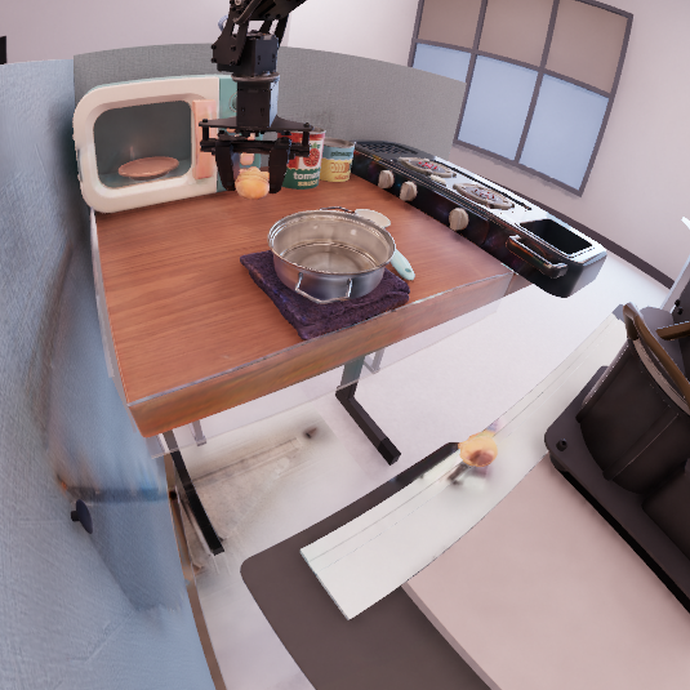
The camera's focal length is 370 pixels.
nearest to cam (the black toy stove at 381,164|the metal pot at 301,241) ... metal pot
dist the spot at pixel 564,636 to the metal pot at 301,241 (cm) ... 34.0
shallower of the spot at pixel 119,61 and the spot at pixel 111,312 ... spot at pixel 111,312
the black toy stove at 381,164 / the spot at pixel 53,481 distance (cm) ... 55.6
